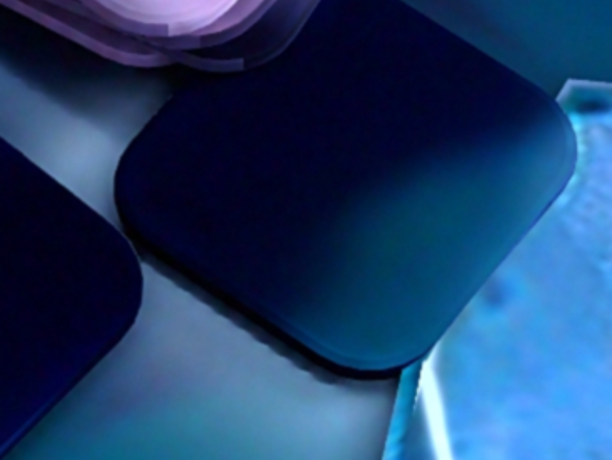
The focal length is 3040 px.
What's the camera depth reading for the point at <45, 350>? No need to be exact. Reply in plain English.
About 50 cm.

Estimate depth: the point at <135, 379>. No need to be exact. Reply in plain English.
Roughly 51 cm.

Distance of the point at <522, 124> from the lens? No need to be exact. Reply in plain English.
The depth is 53 cm.

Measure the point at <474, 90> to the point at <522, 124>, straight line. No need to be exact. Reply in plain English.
Close to 1 cm.

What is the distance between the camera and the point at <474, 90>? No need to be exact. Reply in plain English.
About 53 cm.

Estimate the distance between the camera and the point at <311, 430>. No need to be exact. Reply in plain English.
The point at <311, 430> sits about 50 cm away.

